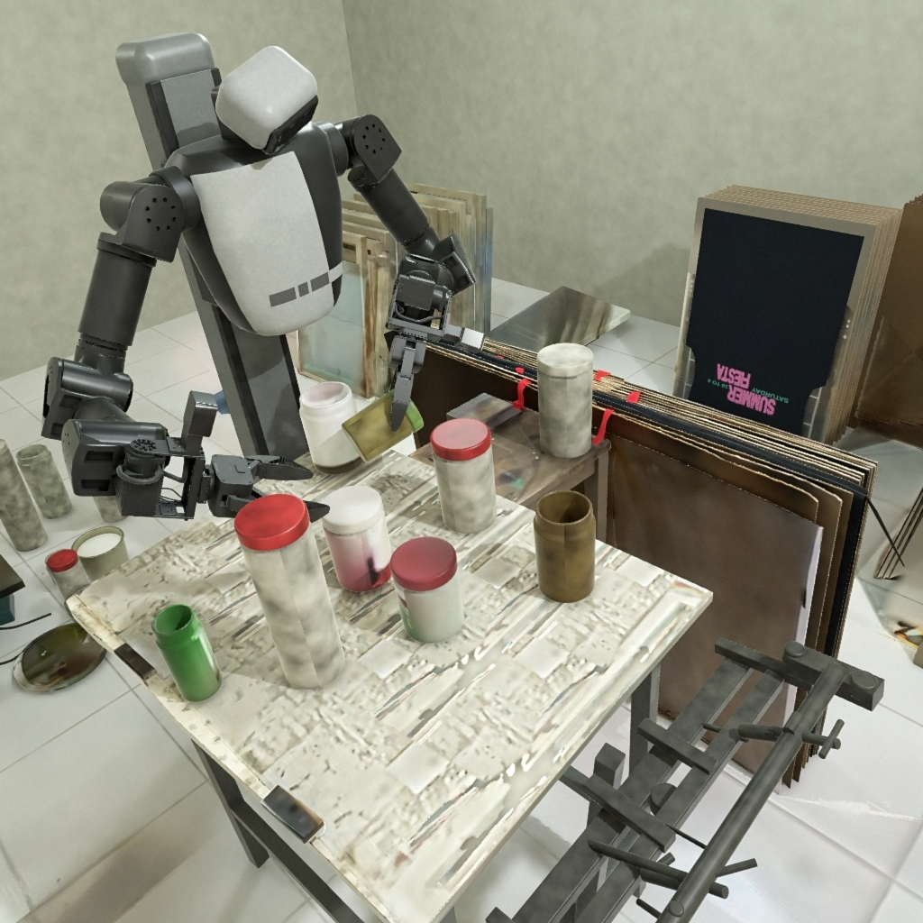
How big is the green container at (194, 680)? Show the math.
Actual size ≈ 13.9 cm
Edges: (166, 607), (210, 697)
Size in the image = √((210 − 166)² + (697 − 607)²) = 100 px
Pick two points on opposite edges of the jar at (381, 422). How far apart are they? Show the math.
Actual size ≈ 8.1 cm
Edges: (369, 404), (396, 444)
Size in the image = √((396 − 369)² + (444 − 404)²) = 48 px
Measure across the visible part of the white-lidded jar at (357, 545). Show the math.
Actual size ≈ 16.3 cm
Edges: (346, 486), (367, 591)
Size in the image = √((367 − 346)² + (591 − 486)²) = 107 px
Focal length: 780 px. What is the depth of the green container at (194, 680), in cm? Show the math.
Depth = focal length × actual size / size in the image = 780 × 13.9 / 100 = 108.4 cm
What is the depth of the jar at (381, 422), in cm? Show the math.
Depth = focal length × actual size / size in the image = 780 × 8.1 / 48 = 131.6 cm
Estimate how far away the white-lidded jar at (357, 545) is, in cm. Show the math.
Depth = focal length × actual size / size in the image = 780 × 16.3 / 107 = 118.8 cm
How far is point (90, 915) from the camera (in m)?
1.598
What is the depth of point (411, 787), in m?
0.921
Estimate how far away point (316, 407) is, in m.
1.389
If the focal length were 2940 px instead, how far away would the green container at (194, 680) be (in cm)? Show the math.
Depth = focal length × actual size / size in the image = 2940 × 13.9 / 100 = 408.7 cm
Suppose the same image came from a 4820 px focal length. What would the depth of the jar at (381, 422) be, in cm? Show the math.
Depth = focal length × actual size / size in the image = 4820 × 8.1 / 48 = 813.4 cm
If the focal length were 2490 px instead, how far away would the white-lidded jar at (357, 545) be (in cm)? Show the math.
Depth = focal length × actual size / size in the image = 2490 × 16.3 / 107 = 379.3 cm
